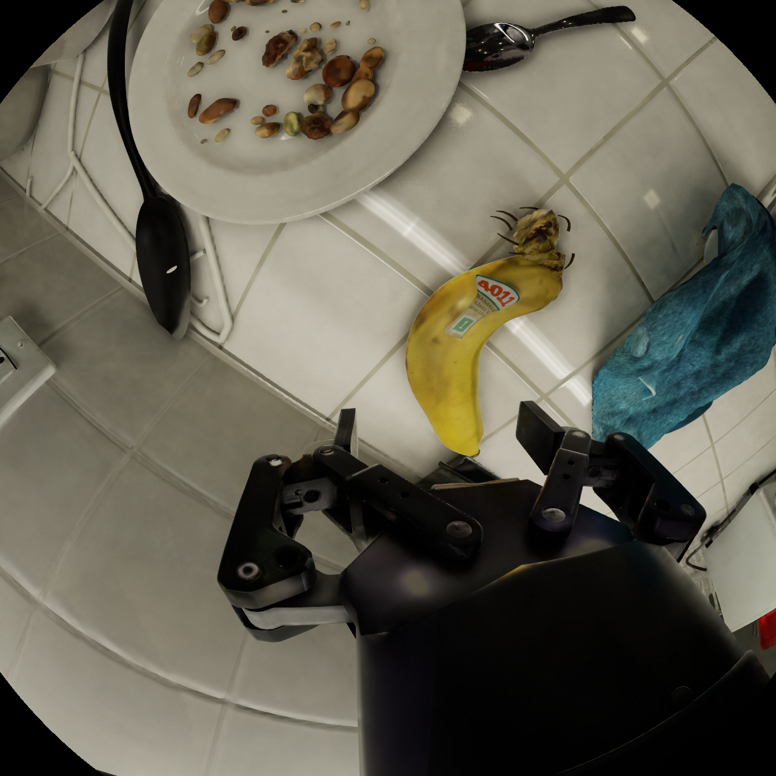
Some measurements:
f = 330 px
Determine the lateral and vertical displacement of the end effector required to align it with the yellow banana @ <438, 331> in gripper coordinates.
0.2 inches to the right; 1.5 inches up
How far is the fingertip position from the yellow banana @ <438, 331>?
2.0 inches
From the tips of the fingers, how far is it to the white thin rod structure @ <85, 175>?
13.5 inches
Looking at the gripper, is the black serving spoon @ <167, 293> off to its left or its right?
left
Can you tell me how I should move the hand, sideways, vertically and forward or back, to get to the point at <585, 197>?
3.6 inches to the right; 5.0 inches up; 0.7 inches forward
